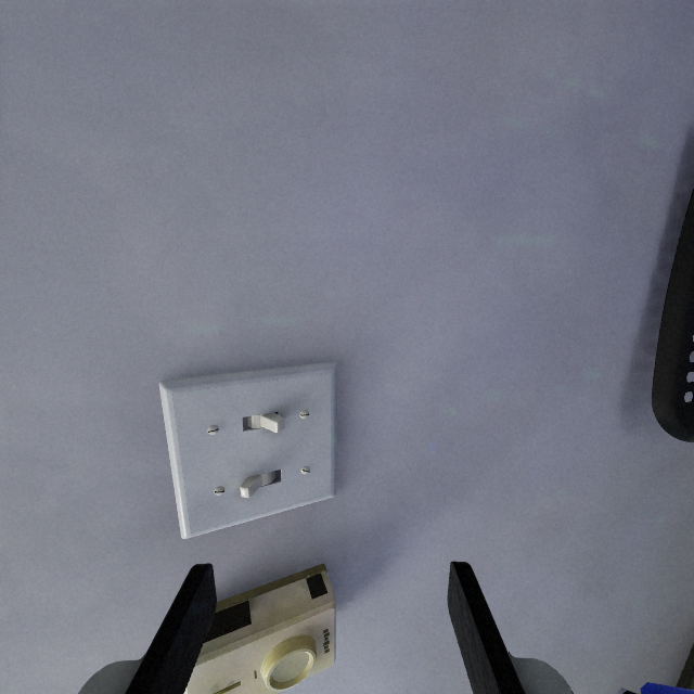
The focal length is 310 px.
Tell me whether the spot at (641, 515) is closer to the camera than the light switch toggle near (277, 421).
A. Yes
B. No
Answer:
B
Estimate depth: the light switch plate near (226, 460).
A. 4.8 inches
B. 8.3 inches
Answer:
B
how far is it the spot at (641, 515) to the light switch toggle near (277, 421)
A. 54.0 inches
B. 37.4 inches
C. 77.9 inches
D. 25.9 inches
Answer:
D
